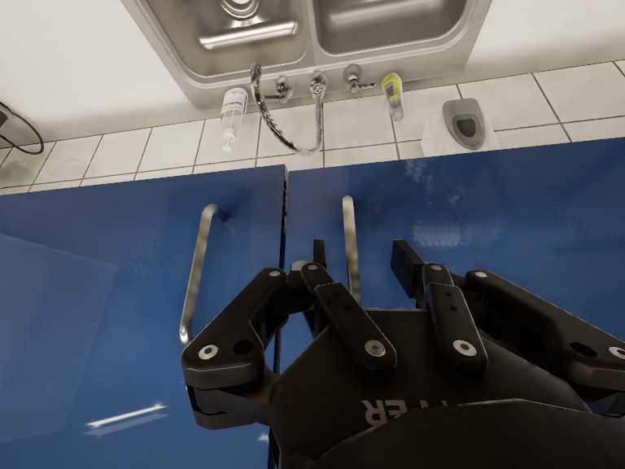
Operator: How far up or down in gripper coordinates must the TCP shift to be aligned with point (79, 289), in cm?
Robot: It's 4.9 cm down in the gripper's frame.
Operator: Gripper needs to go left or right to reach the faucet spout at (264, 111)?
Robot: It's left for the faucet spout at (264, 111).
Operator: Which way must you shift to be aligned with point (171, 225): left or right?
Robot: My answer: left.
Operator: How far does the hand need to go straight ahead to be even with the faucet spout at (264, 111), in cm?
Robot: 38.5 cm.
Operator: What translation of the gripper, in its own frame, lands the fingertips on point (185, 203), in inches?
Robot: You'd move 5.9 in to the left, 0.6 in up and 2.9 in forward.
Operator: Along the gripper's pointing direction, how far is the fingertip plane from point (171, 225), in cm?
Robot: Approximately 5.9 cm.
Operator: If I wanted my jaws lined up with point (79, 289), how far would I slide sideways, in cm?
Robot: 22.9 cm to the left, roughly.
